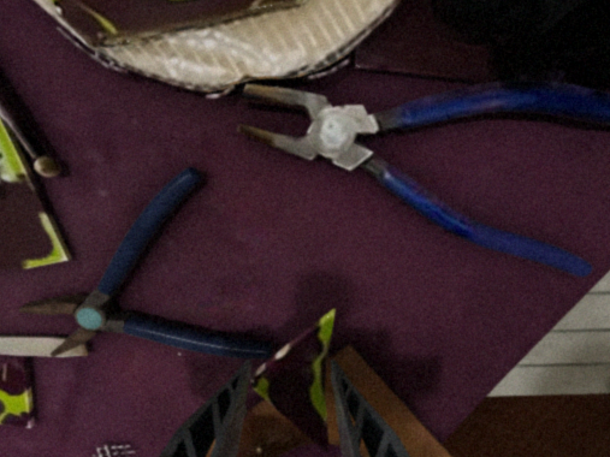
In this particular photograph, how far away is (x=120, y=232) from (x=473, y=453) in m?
1.749

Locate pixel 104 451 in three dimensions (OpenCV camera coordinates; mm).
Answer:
(-143, 158, 196)

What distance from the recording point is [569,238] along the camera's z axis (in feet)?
0.513

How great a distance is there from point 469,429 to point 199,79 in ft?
5.410

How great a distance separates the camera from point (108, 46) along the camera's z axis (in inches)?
4.41

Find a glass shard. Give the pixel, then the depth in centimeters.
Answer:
[306, 360], 12.3 centimeters

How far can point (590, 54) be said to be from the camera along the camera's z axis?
0.112 meters

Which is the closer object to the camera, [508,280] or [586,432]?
[508,280]

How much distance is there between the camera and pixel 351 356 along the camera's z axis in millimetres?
170

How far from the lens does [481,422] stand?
4.009 ft

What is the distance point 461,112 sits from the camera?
119 millimetres

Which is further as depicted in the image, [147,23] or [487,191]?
[487,191]

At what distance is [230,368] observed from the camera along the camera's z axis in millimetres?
177

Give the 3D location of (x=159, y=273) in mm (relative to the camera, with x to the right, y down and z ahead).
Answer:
(-82, 25, 156)

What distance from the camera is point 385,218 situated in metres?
0.150

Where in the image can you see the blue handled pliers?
[343, 125]

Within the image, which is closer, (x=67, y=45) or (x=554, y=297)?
(x=67, y=45)

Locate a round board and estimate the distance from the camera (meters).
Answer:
(327, 15), 0.109 meters

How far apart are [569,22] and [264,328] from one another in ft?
0.652

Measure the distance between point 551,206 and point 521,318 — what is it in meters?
0.069
